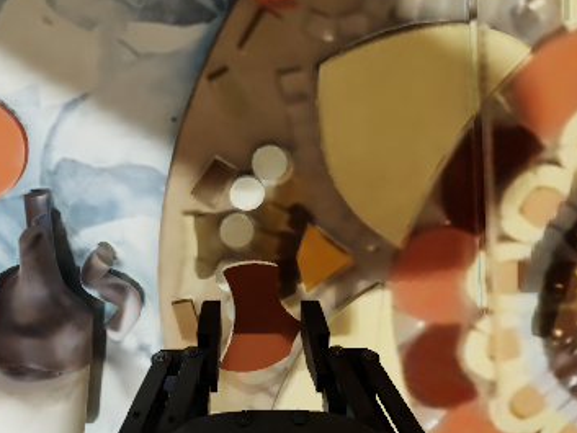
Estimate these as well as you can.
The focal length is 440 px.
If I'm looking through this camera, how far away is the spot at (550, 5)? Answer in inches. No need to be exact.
7 in
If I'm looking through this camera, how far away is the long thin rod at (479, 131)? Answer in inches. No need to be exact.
8 in
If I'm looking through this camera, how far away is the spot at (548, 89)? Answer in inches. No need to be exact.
8 in
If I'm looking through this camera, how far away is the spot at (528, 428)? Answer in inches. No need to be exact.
10 in
